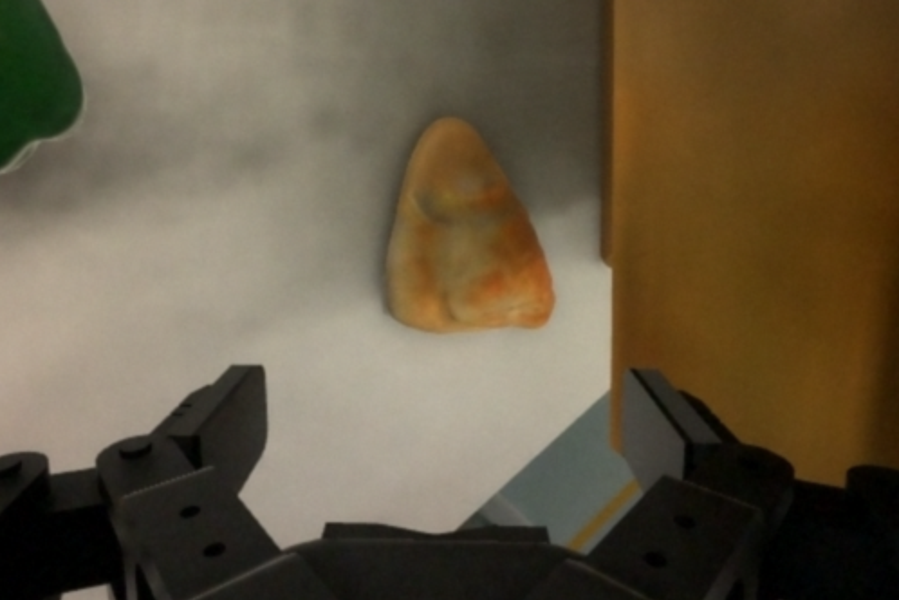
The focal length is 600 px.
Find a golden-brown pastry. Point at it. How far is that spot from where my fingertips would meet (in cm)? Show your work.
Where the fingertips would meet: pixel (442, 393), depth ≈ 15.0 cm
Golden-brown pastry: pixel (484, 228), depth ≈ 32.6 cm
Ahead = object depth - fingertip depth = 32.6 - 15.0 = 17.6 cm
Right of the fingertips ≈ 2.7 cm
Down from the fingertips ≈ -4.0 cm
Straight-line distance = √(ahead² + right² + down²) = √(17.6² + 2.7² + (-4.0)²) = 18.2 cm
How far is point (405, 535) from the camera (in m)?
0.082
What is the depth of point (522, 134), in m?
0.367
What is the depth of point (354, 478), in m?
0.360
